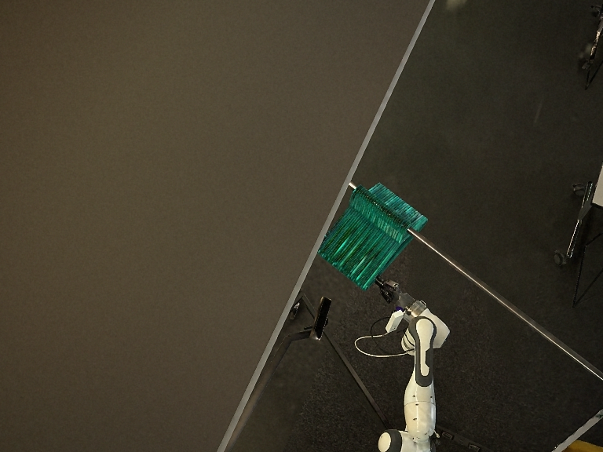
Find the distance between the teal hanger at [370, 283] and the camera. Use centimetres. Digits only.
347
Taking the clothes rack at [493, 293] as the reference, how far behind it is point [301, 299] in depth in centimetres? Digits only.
153
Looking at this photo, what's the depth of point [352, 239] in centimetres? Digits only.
348
